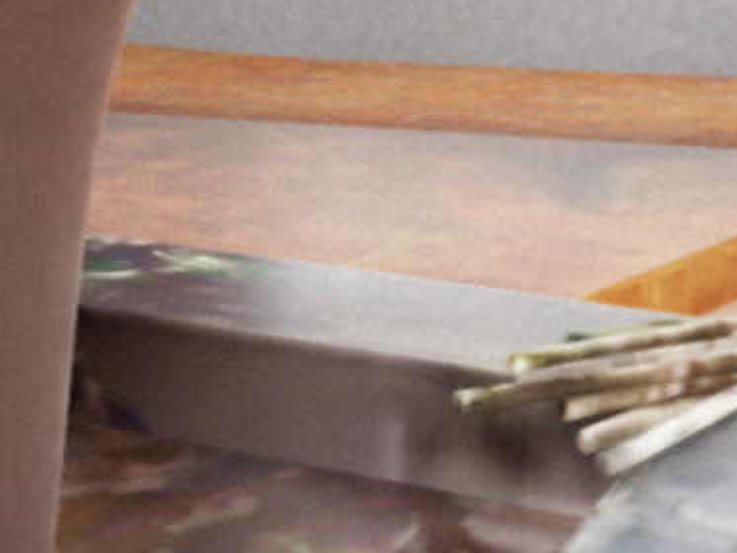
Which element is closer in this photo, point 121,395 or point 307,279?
point 121,395

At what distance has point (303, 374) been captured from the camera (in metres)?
0.29

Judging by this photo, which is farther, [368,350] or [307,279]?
[307,279]

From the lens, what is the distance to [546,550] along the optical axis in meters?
0.27

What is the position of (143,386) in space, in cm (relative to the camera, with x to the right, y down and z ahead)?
(-3.9, 1.9, 30.6)

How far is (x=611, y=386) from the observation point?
25.7cm

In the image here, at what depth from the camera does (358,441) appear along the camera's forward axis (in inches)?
11.48

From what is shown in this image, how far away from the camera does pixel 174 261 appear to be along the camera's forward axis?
1.118 feet

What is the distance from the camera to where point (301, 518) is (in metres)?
0.27

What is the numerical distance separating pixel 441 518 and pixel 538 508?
0.65 inches

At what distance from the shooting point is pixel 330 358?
29.0 cm

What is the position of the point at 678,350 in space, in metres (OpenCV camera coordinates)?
(0.048, 0.011, 0.273)

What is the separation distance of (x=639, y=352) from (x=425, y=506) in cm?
4.2

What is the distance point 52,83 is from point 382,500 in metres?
0.14

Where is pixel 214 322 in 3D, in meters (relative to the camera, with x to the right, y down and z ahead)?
(-0.026, 0.008, 0.301)

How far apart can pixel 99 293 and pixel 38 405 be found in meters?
0.15

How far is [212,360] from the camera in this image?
29.9cm

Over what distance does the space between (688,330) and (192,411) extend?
3.42 inches

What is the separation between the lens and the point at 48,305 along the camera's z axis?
162mm

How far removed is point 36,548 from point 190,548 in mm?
91

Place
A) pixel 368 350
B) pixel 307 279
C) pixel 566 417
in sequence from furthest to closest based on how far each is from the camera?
1. pixel 307 279
2. pixel 368 350
3. pixel 566 417

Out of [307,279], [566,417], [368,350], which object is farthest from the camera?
[307,279]
